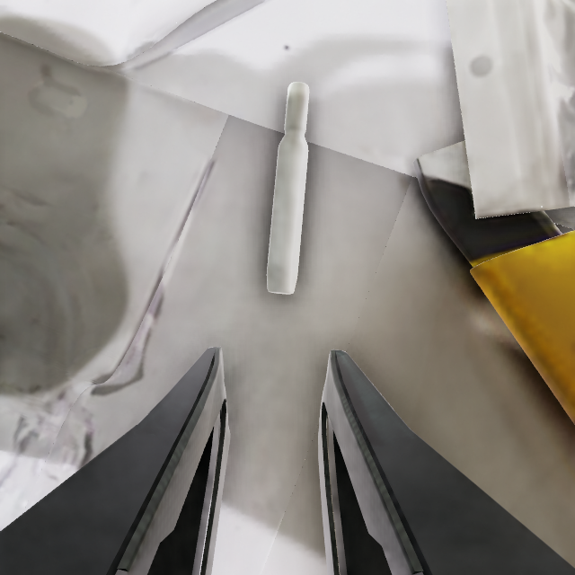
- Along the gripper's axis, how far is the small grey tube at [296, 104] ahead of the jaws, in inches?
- Still 2.1 in.
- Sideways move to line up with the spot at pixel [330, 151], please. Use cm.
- 1.7 cm right or so.
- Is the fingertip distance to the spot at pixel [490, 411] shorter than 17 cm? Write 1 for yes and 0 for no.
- 1
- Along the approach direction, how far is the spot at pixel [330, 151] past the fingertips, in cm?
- 5.4 cm from the fingertips.
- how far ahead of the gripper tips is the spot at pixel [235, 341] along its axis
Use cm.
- 1.8 cm more.
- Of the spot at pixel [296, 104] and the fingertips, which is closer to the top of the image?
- The spot at pixel [296, 104] is nearer the top of the image than the fingertips.
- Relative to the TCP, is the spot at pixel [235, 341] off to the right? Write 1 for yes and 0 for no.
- 0
